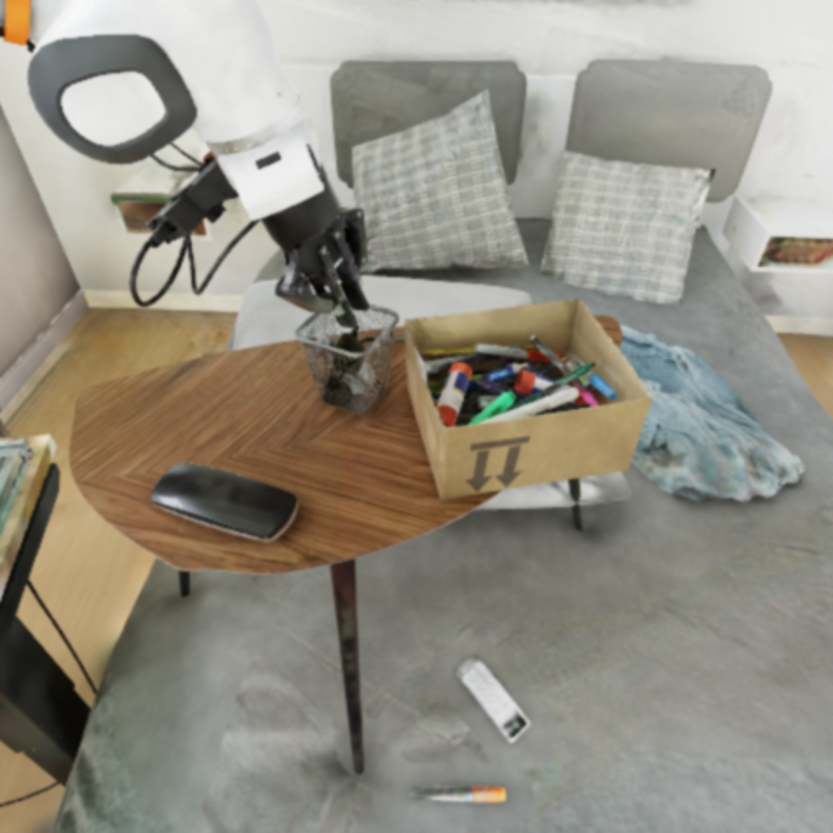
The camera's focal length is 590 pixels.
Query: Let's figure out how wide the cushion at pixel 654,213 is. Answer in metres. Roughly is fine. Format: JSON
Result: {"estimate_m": 0.45}
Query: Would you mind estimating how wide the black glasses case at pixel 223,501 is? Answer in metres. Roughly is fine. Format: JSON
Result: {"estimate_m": 0.06}
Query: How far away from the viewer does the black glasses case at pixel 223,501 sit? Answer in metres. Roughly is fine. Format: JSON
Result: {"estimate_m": 0.62}
